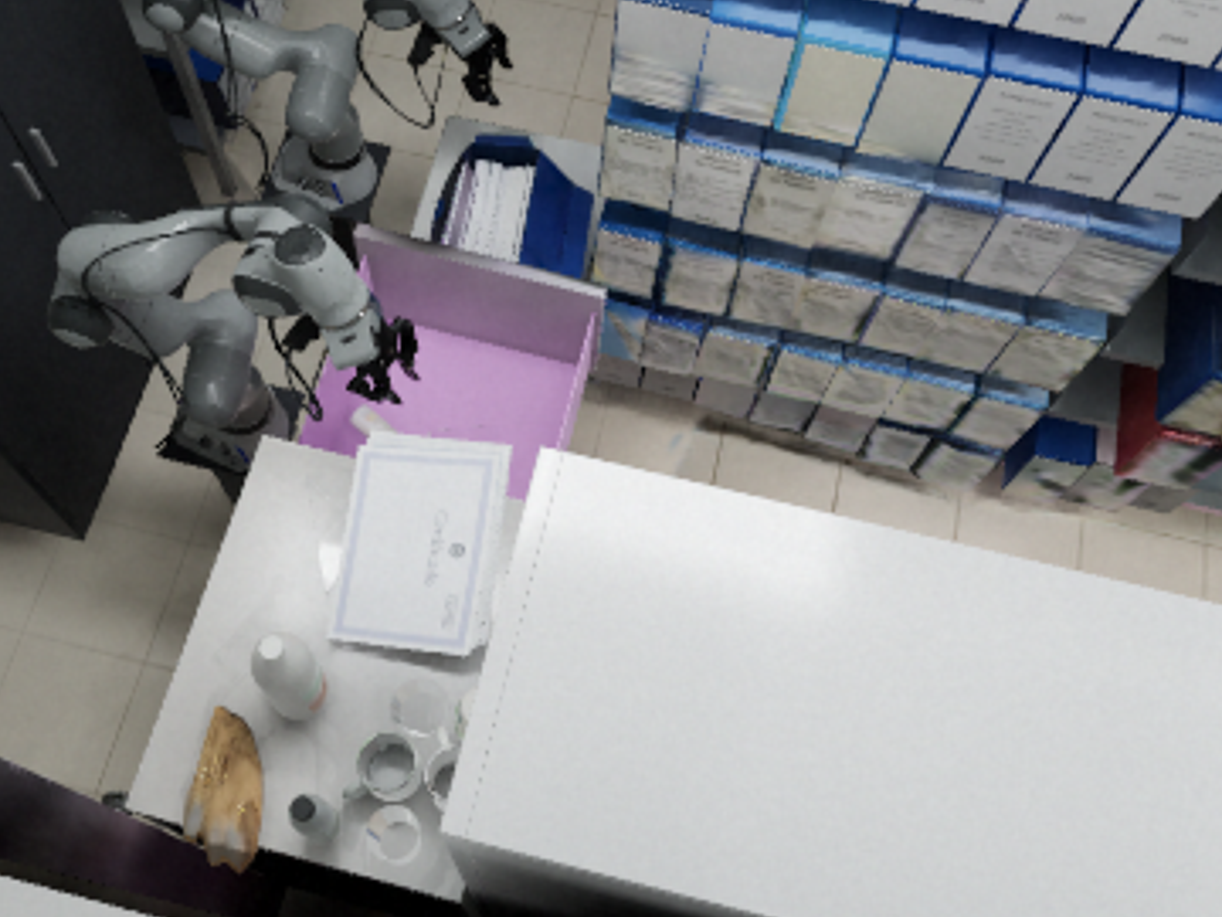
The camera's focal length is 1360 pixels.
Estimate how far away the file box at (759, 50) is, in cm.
204.0
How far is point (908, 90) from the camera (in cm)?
204.7
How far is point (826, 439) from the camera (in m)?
3.368
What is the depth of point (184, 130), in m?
3.610
